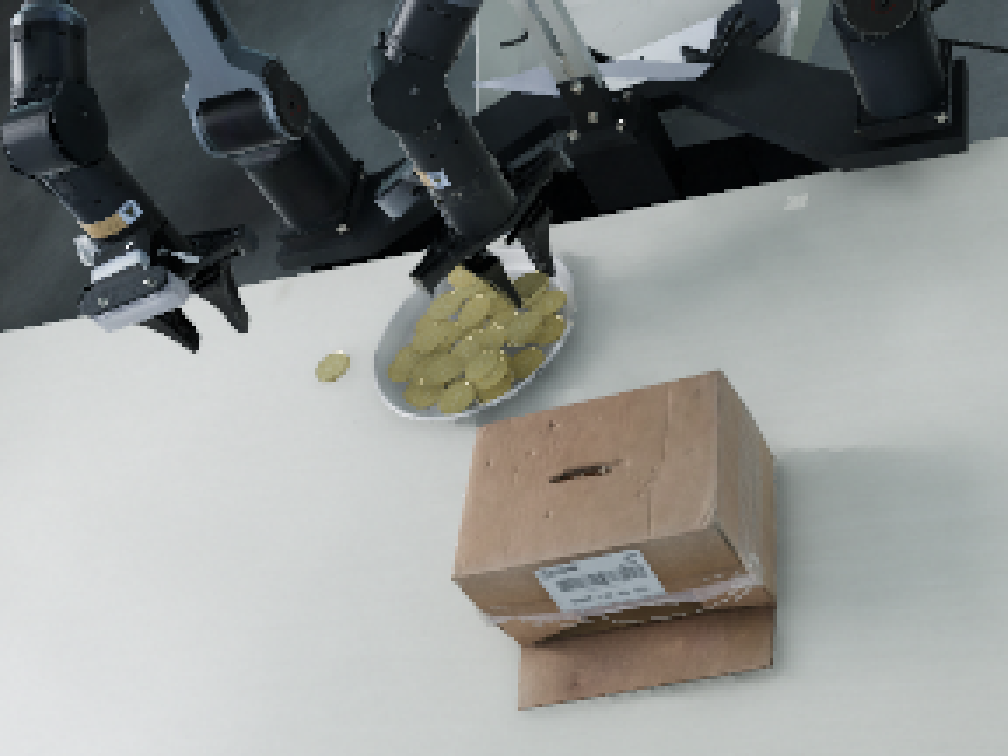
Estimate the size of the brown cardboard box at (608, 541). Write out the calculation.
True size ≈ 23.2 cm
Edge pixels: (451, 569), (776, 513)
Apparent size = √((776 - 451)² + (569 - 513)²) = 330 px
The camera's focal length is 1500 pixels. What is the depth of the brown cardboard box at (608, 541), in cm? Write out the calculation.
Distance from the camera = focal length × true size / apparent size = 1500 × 23.2 / 330 = 105.5 cm
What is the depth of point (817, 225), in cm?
127.1
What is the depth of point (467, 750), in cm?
105.8
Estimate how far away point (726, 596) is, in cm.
103.6
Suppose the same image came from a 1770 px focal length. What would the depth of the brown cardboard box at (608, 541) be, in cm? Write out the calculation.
Distance from the camera = focal length × true size / apparent size = 1770 × 23.2 / 330 = 124.4 cm
